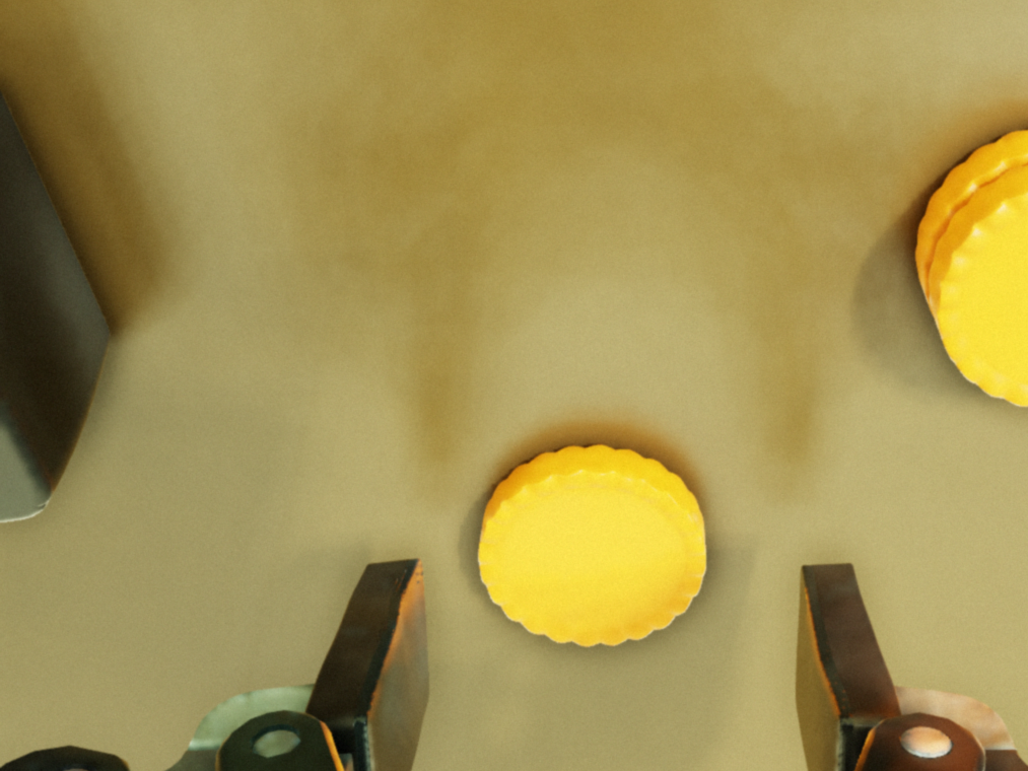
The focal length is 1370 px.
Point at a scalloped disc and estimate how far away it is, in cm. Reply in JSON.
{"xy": [623, 565], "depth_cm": 19.3}
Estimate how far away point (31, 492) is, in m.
0.157
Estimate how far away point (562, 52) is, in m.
0.161
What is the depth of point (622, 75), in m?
0.162
